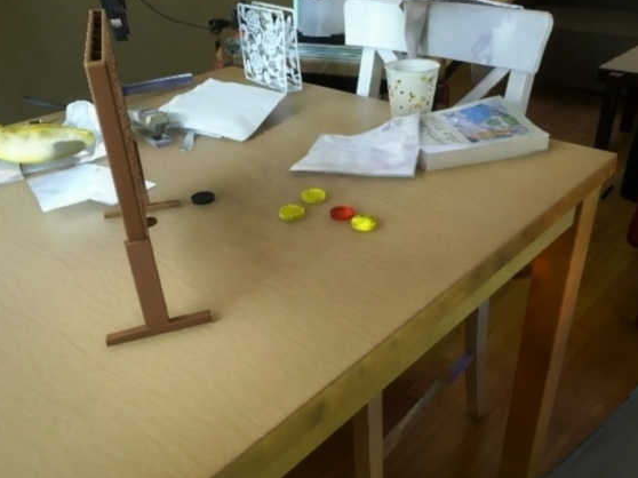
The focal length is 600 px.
Query: Which of the yellow banana-shaped pouch at pixel (29, 142) and the white cloth at pixel (411, 7) is at the front, depth-wise?
Result: The yellow banana-shaped pouch
Query: what's the real distance the white chair at pixel (510, 46) to the yellow banana-shaped pouch at pixel (29, 142)
(in centimetres) Roughly is fine.
Result: 78 cm
Query: Which of the white chair at pixel (510, 46) and the brown rack at pixel (100, 78) is at the front, depth-wise?
Result: The brown rack
Query: How far do you reckon the brown rack at pixel (100, 78) is from the white cloth at pixel (411, 7) in centimetres? Roughly is fine.
Result: 78 cm
Query: So how far away from us is the book at pixel (480, 128) in this picture in centimetres? Roughly is fine.
Result: 92 cm
